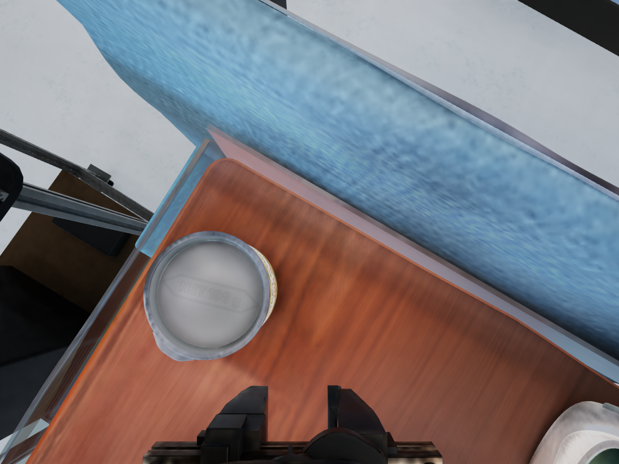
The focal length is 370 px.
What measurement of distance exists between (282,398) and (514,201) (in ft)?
0.593

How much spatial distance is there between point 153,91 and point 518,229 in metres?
0.253

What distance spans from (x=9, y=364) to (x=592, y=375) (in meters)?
0.621

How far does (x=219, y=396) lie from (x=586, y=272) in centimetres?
21.2

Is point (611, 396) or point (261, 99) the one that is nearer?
point (261, 99)

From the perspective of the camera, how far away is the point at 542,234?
0.479 feet

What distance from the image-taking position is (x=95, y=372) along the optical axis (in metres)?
0.239

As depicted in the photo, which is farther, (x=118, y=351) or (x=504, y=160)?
(x=118, y=351)

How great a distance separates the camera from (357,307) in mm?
244

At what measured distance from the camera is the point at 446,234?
224 millimetres

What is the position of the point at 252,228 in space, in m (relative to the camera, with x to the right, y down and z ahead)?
(-0.038, -0.002, 0.250)

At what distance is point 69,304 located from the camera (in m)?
0.730

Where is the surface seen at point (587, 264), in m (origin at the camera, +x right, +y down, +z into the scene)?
(0.111, 0.013, 0.148)

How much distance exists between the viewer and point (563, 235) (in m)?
0.142

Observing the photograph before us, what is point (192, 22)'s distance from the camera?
0.148 m

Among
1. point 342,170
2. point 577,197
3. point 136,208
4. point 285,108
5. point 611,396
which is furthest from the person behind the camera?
point 136,208

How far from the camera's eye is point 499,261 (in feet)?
0.719
